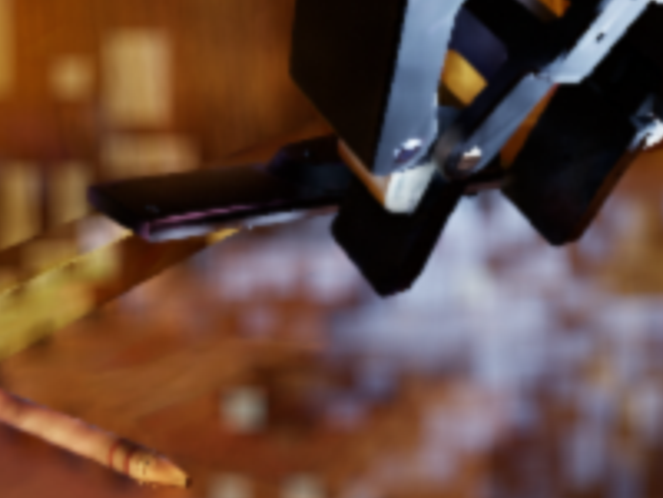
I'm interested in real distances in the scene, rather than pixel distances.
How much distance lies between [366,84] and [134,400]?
157mm

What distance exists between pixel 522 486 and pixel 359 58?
0.113m

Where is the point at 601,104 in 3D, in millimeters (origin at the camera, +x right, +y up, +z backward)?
(57, 31, -245)

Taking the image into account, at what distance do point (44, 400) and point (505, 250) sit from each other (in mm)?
190

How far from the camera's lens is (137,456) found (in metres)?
0.250

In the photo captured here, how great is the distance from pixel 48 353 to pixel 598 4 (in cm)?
22.3

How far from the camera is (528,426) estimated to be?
10.74 inches

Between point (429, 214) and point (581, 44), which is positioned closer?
point (581, 44)

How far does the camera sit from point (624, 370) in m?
0.303

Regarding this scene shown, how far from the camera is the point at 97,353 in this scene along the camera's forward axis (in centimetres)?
34.1

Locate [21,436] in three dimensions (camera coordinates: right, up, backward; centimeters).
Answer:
(-8.2, -5.0, -28.2)

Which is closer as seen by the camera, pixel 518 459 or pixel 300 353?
pixel 518 459

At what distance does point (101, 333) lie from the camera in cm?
36.0

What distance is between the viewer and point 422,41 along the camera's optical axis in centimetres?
16.6

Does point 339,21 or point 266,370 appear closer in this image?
point 339,21

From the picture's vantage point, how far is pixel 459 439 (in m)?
0.268

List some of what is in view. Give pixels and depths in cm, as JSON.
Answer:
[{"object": "crayon", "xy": [48, 419], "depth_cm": 27.3}]

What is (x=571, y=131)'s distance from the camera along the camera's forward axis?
0.252 metres
